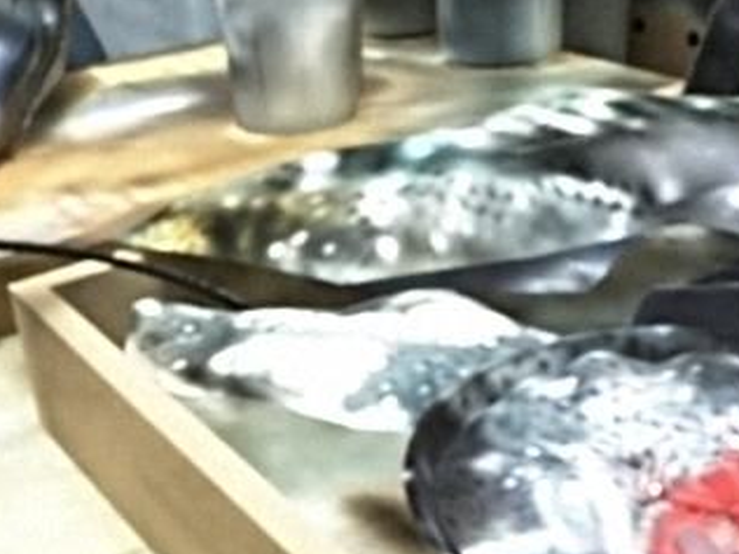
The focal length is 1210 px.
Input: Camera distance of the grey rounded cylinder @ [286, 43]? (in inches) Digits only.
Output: 13.6
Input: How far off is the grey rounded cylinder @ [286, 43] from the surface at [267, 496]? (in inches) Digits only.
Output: 7.9
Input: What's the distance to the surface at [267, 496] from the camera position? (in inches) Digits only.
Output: 6.7
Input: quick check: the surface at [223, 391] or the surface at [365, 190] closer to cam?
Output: surface at [223, 391]
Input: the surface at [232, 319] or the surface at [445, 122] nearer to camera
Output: surface at [232, 319]
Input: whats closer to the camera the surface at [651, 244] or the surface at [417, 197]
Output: surface at [417, 197]
